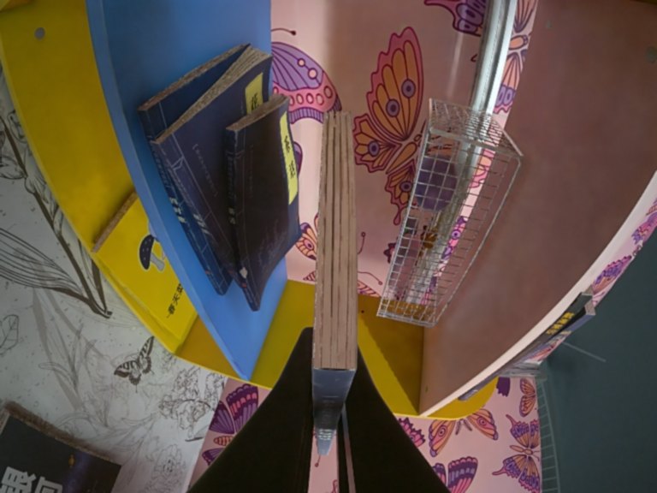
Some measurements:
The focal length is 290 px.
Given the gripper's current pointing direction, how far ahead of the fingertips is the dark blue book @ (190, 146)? About 86 mm
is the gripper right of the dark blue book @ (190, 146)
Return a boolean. True
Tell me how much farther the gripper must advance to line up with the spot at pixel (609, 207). About 36 mm
